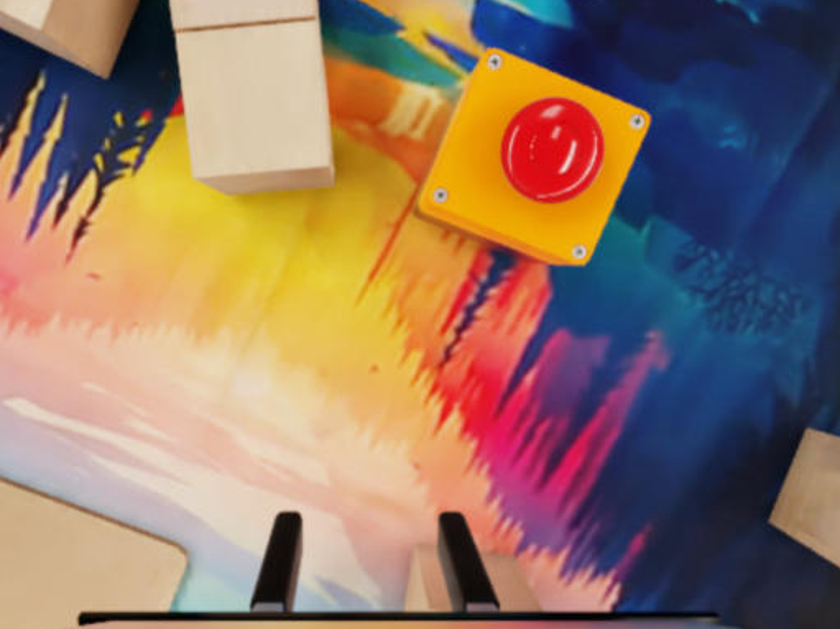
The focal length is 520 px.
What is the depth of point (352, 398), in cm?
29.0
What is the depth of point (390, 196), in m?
0.277
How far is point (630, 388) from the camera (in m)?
0.289
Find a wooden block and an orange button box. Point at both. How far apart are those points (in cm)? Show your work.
Wooden block: pixel (239, 150), depth: about 21.7 cm
Orange button box: pixel (518, 196), depth: about 21.7 cm
Difference across the image: about 11.8 cm
Depth difference = 21.7 - 21.7 = 0.0 cm
Distance = sqrt(difference across the image^2 + depth difference^2) = sqrt(11.8^2 + 0.0^2) = 11.8 cm
